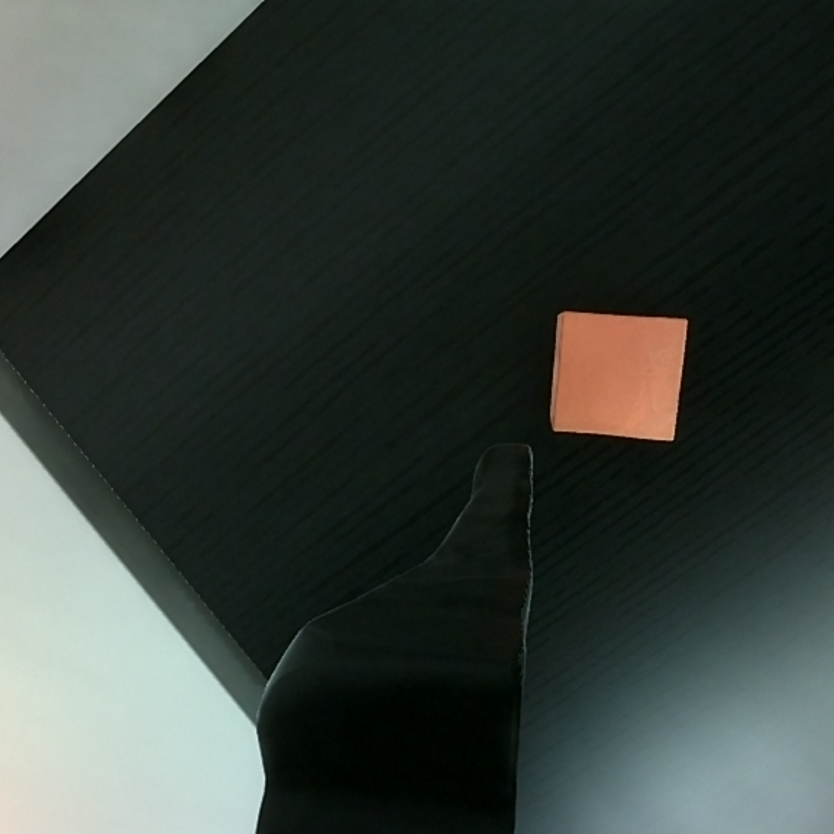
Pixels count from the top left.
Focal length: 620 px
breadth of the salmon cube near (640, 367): 3.6 cm
